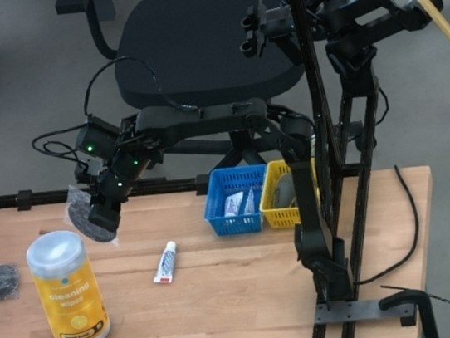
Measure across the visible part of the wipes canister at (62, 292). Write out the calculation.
Physical size ≈ 10.7 cm
Opposite edges: (40, 300), (96, 281)
Apparent size = √((96 - 40)² + (300 - 281)²) = 59 px
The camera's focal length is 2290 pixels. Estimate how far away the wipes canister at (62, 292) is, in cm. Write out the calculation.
Distance = focal length × physical size / apparent size = 2290 × 10.7 / 59 = 415.3 cm
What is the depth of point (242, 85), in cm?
545.1
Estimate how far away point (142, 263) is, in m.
4.457
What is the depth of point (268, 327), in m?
4.247
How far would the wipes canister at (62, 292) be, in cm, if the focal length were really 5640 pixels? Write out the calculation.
Distance = focal length × physical size / apparent size = 5640 × 10.7 / 59 = 1022.8 cm
